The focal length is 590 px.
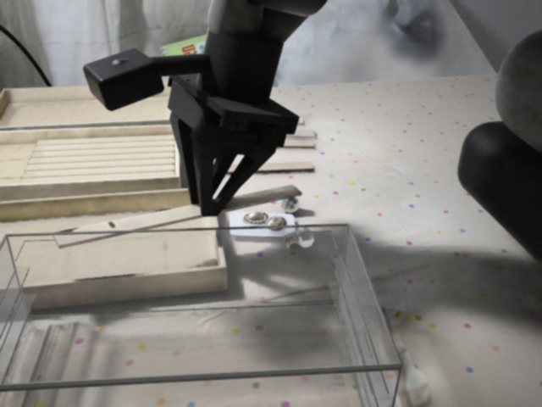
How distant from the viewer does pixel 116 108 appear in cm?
38.6

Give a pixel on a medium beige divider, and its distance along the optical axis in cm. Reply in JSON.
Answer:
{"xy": [279, 166], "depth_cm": 65.0}

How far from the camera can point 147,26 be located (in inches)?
38.64

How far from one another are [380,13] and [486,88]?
0.229 m

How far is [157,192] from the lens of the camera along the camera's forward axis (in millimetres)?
558

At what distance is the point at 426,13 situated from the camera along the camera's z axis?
39.42 inches

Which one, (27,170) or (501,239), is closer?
(501,239)

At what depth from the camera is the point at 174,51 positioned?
1006mm

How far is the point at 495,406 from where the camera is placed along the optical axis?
0.383m

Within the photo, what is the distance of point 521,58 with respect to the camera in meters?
0.439

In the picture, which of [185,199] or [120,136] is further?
[120,136]

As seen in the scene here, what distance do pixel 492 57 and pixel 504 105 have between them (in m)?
0.870

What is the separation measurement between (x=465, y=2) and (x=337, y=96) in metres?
0.501

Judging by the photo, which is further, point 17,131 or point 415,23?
point 415,23

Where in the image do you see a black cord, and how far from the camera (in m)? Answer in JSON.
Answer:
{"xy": [35, 65], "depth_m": 0.773}

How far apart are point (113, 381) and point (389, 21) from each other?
0.860 m

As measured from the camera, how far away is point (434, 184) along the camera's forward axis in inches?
24.97

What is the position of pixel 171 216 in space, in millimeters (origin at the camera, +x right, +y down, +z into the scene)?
(-80, 11, 470)

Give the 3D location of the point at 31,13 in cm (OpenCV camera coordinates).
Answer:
(-36.0, -28.5, 88.3)
